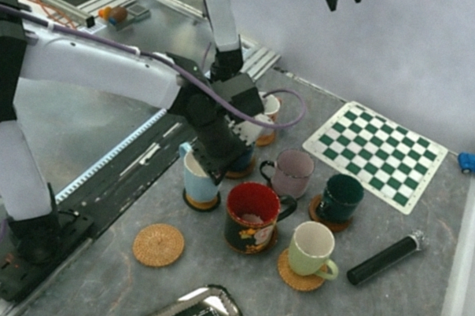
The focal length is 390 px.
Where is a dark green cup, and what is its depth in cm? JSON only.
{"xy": [342, 188], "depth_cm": 92.3}
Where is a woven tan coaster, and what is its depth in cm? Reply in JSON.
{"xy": [151, 243], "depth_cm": 78.3}
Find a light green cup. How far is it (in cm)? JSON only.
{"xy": [309, 241], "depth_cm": 82.6}
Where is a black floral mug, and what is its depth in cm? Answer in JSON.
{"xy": [248, 233], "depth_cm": 74.7}
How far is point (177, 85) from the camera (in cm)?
51.9
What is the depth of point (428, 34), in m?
1.04
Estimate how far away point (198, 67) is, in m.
0.57
